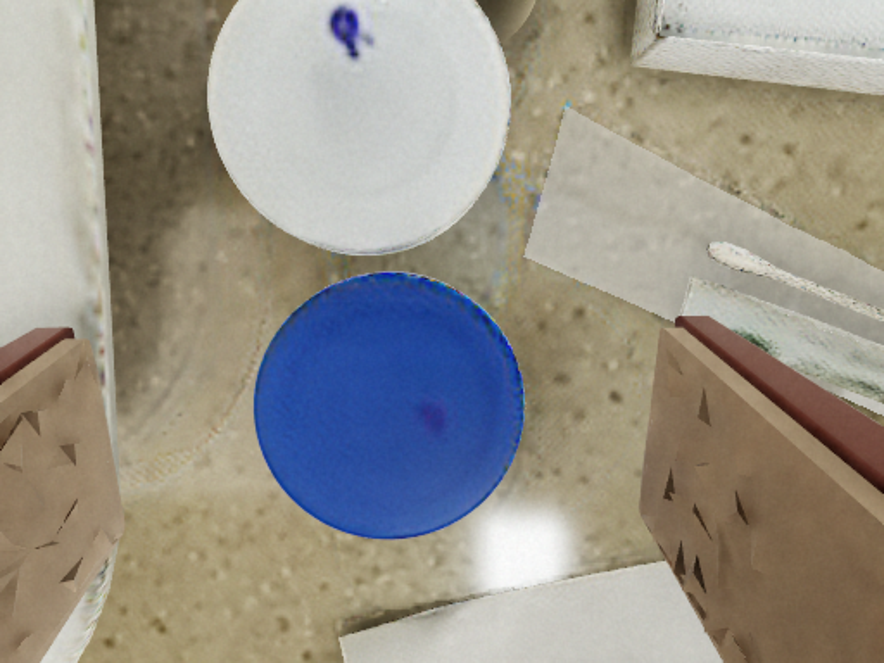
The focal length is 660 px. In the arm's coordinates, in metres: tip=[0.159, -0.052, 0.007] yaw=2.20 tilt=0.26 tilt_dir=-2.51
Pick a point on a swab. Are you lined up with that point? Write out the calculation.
Swab: at (732, 254)
Spot straight below the gripper: (390, 386)
Offset right in the picture ~ 0.075 m
Offset up in the picture ~ 0.020 m
Picture right, in the arm's axes = (cos(yaw), sin(yaw)) = (cos(2.20), sin(2.20)) = (-0.589, 0.808)
Picture up, in the arm's axes = (-sin(yaw), cos(yaw)) = (-0.808, -0.589)
Move = offset right * picture right + offset up * picture up = 0.075 * (-0.589, 0.808) + 0.020 * (-0.808, -0.589) = (-0.060, 0.049) m
Goal = tip + move = (0.159, -0.052) + (-0.060, 0.049) = (0.099, -0.003) m
Distance to move = sqrt((-0.060)**2 + 0.049**2) = 0.077 m
Lined up (within 0.02 m)? 0.077 >= 0.02, so no
